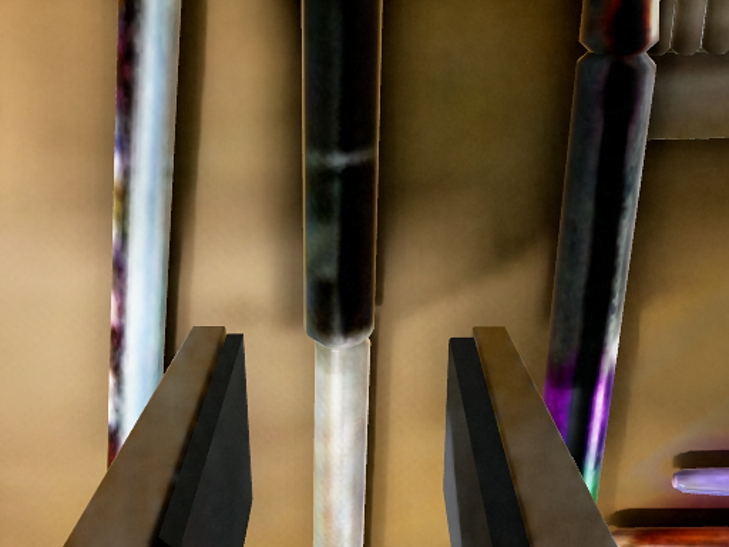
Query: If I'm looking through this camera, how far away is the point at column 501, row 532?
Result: Its depth is about 0.072 metres.
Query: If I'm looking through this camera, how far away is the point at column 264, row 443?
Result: Its depth is about 0.149 metres.
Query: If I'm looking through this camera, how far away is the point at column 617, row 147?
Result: Its depth is about 0.115 metres.
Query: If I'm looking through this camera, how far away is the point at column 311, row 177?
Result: Its depth is about 0.123 metres.
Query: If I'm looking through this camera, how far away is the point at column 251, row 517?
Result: Its depth is about 0.155 metres.
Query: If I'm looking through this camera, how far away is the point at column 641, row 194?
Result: Its depth is about 0.133 metres.
